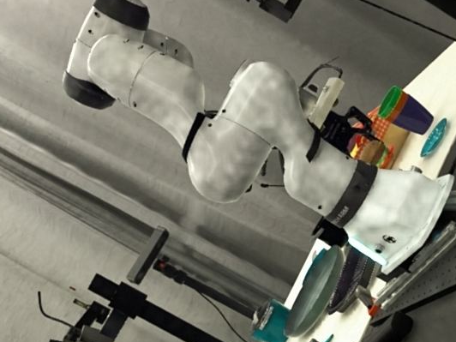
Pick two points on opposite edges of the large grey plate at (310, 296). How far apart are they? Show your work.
Physical size ≈ 23.6 cm
Edge pixels: (291, 337), (341, 249)
Size in the image = sqrt((341 - 291)^2 + (337 - 249)^2) = 101 px
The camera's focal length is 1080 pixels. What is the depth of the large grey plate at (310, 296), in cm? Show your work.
Distance from the camera = focal length * physical size / size in the image = 1080 * 23.6 / 101 = 252.4 cm
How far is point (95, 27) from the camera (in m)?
1.89
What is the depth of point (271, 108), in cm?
178.9
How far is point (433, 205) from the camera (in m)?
1.77
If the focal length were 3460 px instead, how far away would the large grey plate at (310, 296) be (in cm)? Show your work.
Distance from the camera = focal length * physical size / size in the image = 3460 * 23.6 / 101 = 808.5 cm
